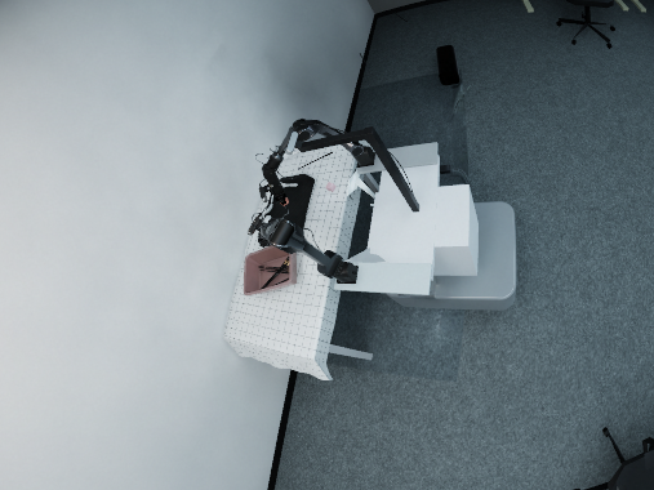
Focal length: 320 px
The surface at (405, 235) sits 1.32 m from the camera.
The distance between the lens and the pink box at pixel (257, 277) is 1.64 m.
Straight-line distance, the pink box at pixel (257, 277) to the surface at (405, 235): 0.79 m.
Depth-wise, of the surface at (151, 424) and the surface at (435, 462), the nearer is the surface at (151, 424).
